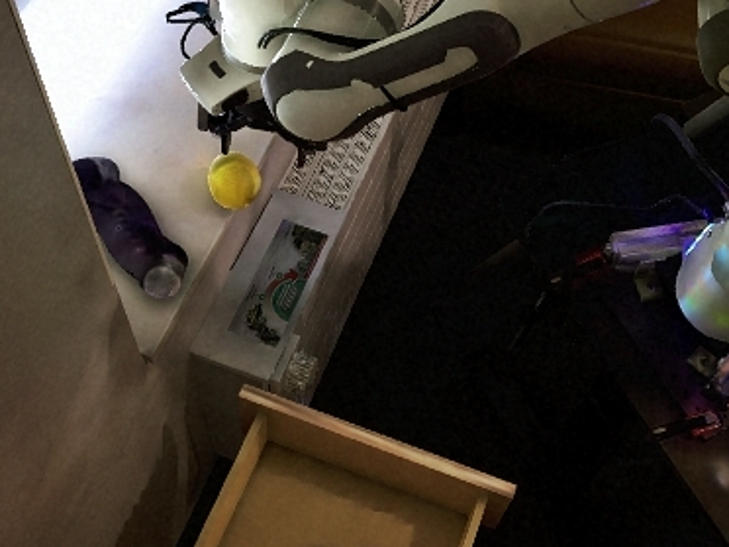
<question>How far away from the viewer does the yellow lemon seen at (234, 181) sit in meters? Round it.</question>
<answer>1.4 m</answer>
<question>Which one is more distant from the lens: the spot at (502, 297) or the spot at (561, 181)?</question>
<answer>the spot at (502, 297)</answer>
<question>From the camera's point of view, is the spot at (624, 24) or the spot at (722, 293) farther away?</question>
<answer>the spot at (624, 24)</answer>
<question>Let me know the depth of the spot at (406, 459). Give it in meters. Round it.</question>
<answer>1.4 m</answer>
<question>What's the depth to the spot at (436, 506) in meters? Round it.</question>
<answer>1.5 m</answer>
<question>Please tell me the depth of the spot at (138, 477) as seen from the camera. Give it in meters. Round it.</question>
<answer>1.5 m</answer>
